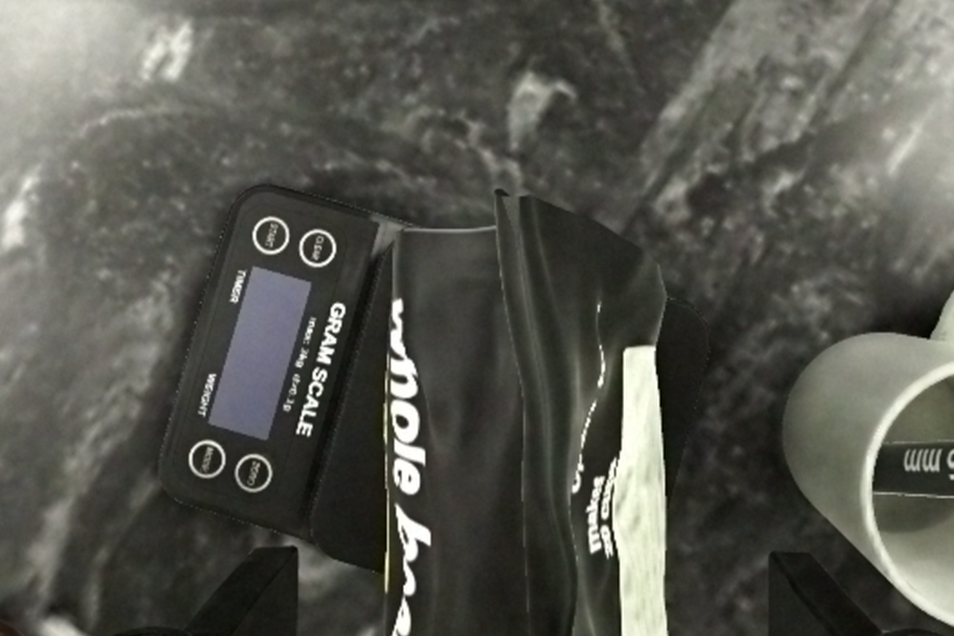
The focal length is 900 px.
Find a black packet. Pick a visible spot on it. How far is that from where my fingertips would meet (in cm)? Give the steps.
Where the fingertips would meet: at (531, 582), depth ≈ 16.0 cm
Black packet: at (507, 489), depth ≈ 17.2 cm
Forward = object depth − fingertip depth = 17.2 − 16.0 = 1.2 cm
Right of the fingertips ≈ -0.5 cm
Down from the fingertips ≈ -1.3 cm
Distance = √(forward² + right² + down²) = √(1.2² + (-0.5)² + (-1.3)²) = 1.8 cm
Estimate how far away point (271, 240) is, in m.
0.352
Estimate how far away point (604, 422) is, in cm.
18.8
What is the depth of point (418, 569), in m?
0.201
